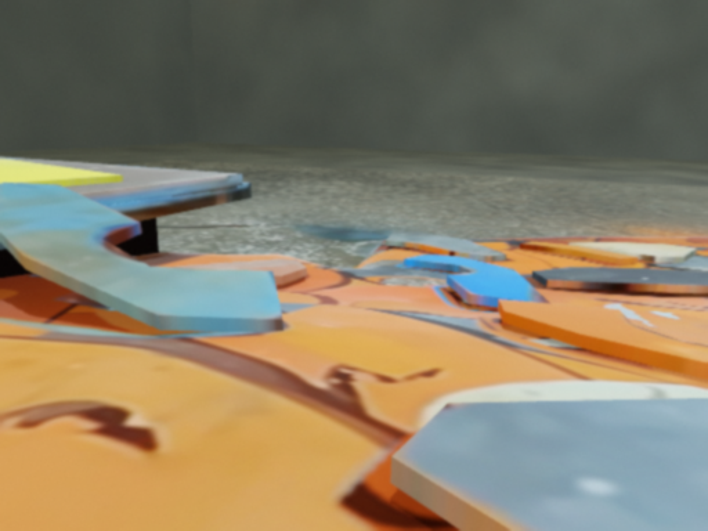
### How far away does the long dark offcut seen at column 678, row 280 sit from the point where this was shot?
0.324 m

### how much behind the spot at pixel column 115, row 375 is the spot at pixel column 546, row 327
0.045 m

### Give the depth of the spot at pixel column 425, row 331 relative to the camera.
0.194 m

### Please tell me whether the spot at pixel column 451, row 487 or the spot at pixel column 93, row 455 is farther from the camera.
the spot at pixel column 93, row 455

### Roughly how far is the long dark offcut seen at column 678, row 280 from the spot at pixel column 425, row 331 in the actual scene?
0.215 m

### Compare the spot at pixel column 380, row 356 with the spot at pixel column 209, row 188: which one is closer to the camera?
the spot at pixel column 380, row 356

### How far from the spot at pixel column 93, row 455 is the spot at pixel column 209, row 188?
0.288 m

